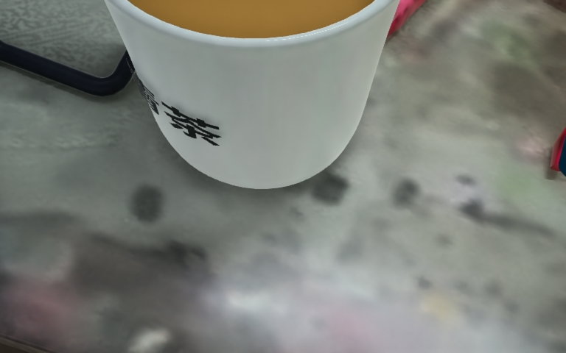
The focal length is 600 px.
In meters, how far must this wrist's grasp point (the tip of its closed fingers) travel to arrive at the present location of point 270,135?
0.054

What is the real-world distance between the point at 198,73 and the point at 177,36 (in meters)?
0.014

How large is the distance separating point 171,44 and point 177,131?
0.047 m

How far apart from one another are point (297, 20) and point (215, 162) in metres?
0.044

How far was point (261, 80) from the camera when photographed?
12.0 cm

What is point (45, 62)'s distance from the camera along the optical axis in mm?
194

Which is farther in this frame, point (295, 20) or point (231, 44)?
point (295, 20)

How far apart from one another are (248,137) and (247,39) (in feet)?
0.134

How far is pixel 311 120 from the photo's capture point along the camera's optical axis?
0.465 feet

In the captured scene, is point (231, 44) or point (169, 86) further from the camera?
point (169, 86)

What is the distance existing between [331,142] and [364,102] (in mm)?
14

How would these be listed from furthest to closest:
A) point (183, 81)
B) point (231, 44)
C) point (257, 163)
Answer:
point (257, 163), point (183, 81), point (231, 44)

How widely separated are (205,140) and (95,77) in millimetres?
64

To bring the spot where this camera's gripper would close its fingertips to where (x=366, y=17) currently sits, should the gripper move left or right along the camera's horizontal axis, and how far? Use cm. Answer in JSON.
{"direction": "right", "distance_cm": 1.7}

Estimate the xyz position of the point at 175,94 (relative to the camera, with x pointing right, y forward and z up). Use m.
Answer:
(-0.024, 0.136, 0.019)

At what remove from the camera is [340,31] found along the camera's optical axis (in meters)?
0.108

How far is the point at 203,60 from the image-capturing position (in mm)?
115

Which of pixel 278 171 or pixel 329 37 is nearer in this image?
pixel 329 37

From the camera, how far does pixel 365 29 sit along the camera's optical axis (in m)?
0.115

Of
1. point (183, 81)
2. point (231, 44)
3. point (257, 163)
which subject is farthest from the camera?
point (257, 163)

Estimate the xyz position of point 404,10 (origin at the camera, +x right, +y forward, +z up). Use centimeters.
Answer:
(4.1, 20.4, 5.6)

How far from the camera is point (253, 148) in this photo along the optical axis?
5.90 inches

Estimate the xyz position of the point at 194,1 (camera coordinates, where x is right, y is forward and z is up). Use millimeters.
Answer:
(-22, 147, 43)

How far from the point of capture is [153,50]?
0.122 m

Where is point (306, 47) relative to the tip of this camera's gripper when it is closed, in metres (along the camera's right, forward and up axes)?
(0.006, 0.020, 0.015)

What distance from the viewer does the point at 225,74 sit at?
0.119 meters
